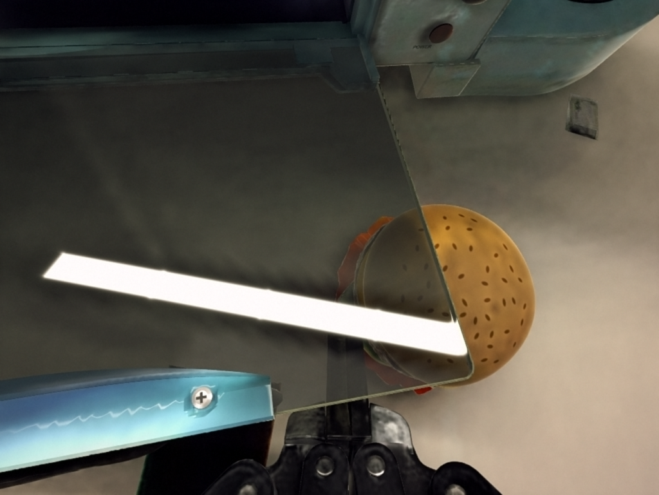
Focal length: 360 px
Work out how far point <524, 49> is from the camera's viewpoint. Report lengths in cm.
Roughly 17.9 cm.
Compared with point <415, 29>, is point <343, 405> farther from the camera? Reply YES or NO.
NO.
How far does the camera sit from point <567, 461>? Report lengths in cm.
Roughly 17.1 cm.
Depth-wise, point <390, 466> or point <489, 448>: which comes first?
Point <390, 466>.
